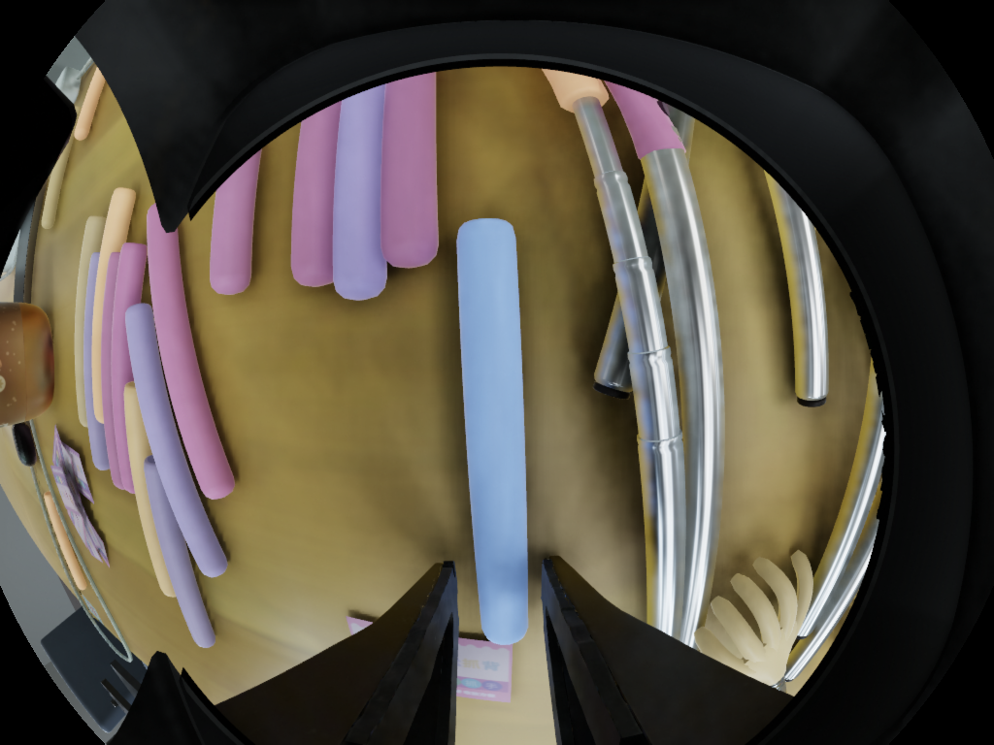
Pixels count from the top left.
1. Side offset from my fingertips to the purple rod seen at 159,410? (Unit: meters)
0.122 m left
2. By how much should the gripper move forward to bring its tips level with the pink rod seen at 163,250? (Unit: meters)
0.021 m
3. how far pixel 396,188 from gripper fingers
(Unit: meters)
0.098 m
4. how much up/down does the arm need to go, in the tool frame, to face the purple rod seen at 159,410 straight on
(Unit: meters)
0.038 m up
5. Would moving the gripper 0.034 m in its pointing direction leave it still before the purple rod seen at 159,410? (Y/N)
N
6. Hey, is pixel 120,432 within 0.09 m of your fingertips right now? (Y/N)
N
